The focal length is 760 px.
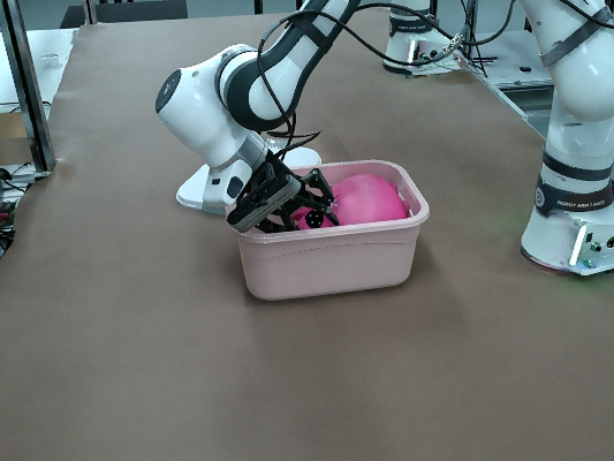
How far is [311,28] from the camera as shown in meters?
1.014

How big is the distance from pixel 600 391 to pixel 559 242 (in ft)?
1.018

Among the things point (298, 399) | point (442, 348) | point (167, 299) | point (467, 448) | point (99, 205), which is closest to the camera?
point (467, 448)

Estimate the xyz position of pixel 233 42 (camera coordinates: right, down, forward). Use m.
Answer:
(-0.247, -0.630, 2.533)

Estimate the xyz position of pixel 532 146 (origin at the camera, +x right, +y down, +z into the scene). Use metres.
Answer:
(0.530, -0.196, 1.784)

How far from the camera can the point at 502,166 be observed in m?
1.699

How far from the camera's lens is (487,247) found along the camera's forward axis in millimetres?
1411

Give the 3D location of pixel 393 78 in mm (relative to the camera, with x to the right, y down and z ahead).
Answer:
(251, -439, 2200)

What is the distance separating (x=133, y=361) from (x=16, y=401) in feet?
0.564

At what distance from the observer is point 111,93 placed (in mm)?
2132

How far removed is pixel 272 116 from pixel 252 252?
0.267 meters

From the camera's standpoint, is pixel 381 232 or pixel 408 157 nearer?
pixel 381 232

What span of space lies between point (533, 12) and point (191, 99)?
533 millimetres

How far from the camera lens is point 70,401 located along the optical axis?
1076 mm

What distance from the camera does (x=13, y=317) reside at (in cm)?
124.7

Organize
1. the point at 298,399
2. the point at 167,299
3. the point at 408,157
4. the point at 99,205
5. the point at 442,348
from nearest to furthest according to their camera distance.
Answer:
the point at 298,399
the point at 442,348
the point at 167,299
the point at 99,205
the point at 408,157

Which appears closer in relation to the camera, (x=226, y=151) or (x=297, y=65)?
(x=297, y=65)

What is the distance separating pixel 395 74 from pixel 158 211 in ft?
3.228

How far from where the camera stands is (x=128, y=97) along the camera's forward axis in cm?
210.6

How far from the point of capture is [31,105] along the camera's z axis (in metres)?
1.605

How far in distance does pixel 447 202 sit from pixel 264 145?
54.9 centimetres

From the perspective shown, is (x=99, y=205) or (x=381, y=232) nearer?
(x=381, y=232)

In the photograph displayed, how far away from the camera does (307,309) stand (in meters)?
1.254
